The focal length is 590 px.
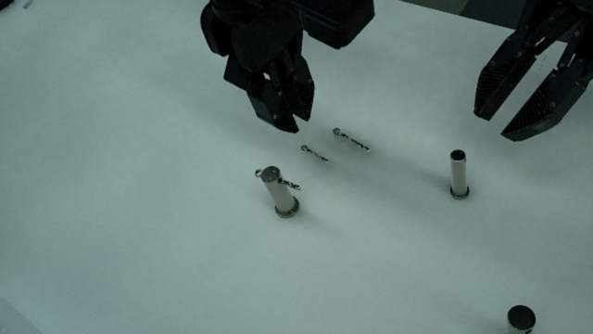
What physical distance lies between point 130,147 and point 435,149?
14.46 inches

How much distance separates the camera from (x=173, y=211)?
651 millimetres

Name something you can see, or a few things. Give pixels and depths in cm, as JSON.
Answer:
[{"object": "thick silver metal pin", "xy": [287, 201], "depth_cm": 59.1}, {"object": "thin silver metal pin", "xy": [460, 191], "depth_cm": 56.1}]

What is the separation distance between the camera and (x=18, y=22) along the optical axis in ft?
3.100

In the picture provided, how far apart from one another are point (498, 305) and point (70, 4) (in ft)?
2.565

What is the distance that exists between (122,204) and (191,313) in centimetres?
17.1

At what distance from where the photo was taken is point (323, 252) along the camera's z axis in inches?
22.69

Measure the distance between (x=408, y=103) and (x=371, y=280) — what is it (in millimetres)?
213

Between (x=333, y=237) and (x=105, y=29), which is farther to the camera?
(x=105, y=29)

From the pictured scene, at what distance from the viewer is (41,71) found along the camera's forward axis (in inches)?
33.70

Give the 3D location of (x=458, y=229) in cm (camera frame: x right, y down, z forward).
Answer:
(15.2, 5.9, 55.5)

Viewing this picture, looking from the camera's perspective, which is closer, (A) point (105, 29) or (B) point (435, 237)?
(B) point (435, 237)

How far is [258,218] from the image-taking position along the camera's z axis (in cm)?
61.8

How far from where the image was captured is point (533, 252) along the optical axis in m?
0.524

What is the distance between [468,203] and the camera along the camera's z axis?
0.567 m

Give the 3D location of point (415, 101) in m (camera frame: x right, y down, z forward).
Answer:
(0.132, -0.072, 0.653)

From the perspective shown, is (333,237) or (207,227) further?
(207,227)

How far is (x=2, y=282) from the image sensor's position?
65.6 centimetres
